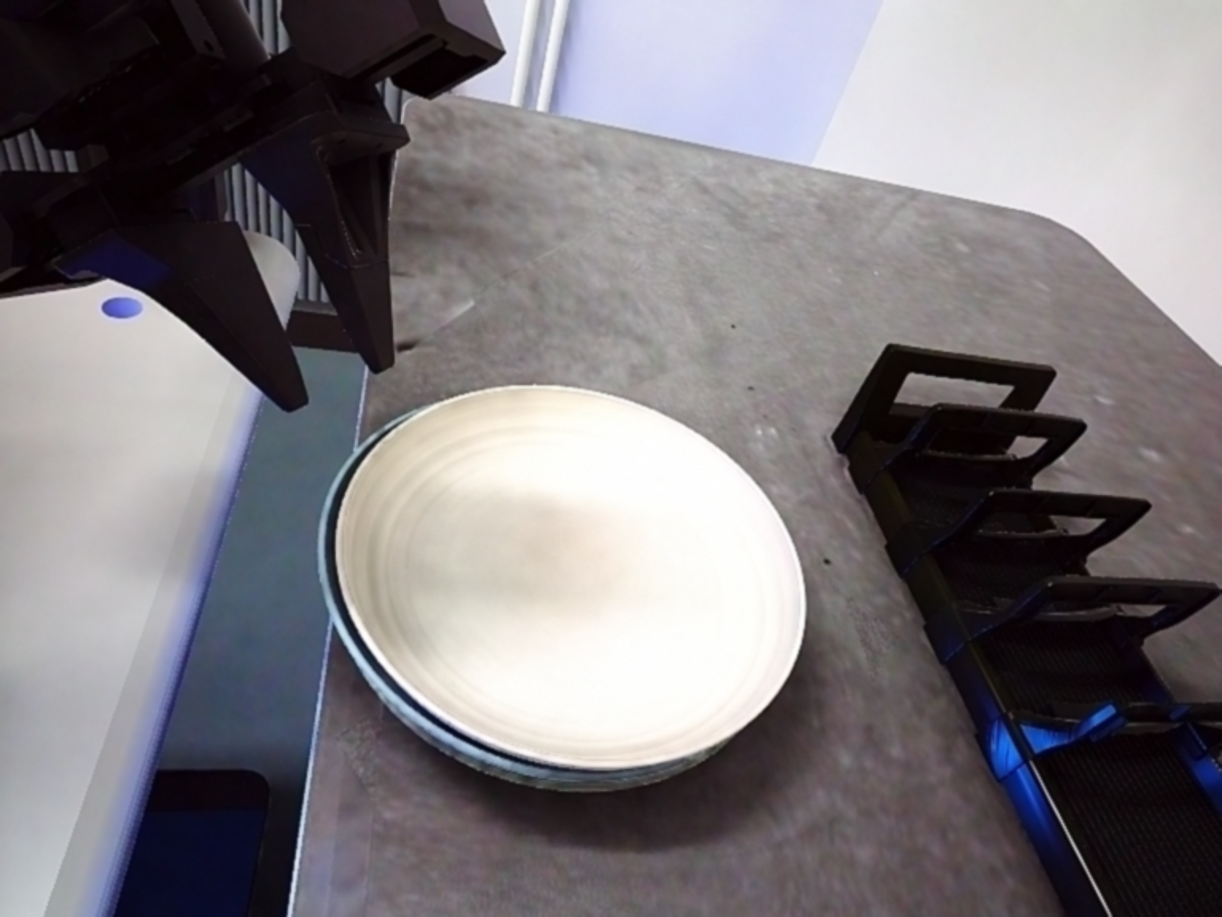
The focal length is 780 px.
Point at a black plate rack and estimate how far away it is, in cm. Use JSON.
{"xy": [1151, 852], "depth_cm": 33.7}
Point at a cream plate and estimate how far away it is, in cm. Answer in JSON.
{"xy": [474, 542], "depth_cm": 34.5}
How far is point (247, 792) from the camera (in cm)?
82.9
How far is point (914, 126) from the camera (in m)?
1.25
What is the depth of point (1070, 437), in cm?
45.9
